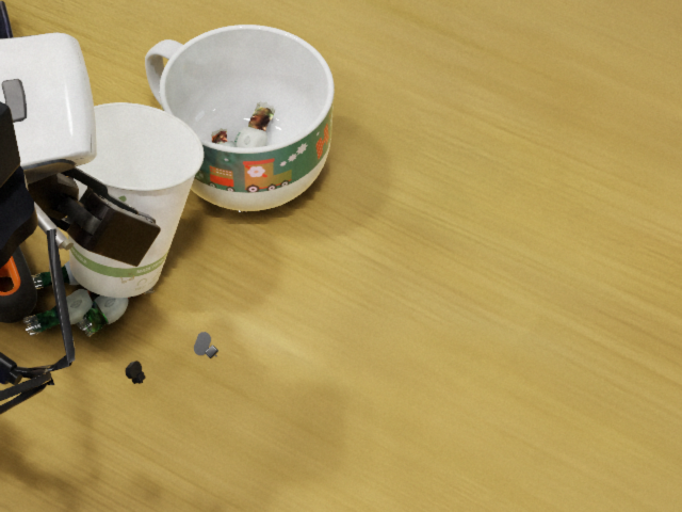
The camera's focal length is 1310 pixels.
Say the depth of pixel (106,17). In inches, please. No need to be exact.
I'd say 42in.
Please give distance of pixel (398,387) from pixel (189,32). In inches, please. No need to be exact.
Estimated: 14in.
Judging by depth only, is pixel (540,69) nearer to the viewer than pixel (320,324)? (yes/no)
No
Please report the distance between the lens and pixel (459,172). In inches, please. No need to be exact.
38in, roughly.
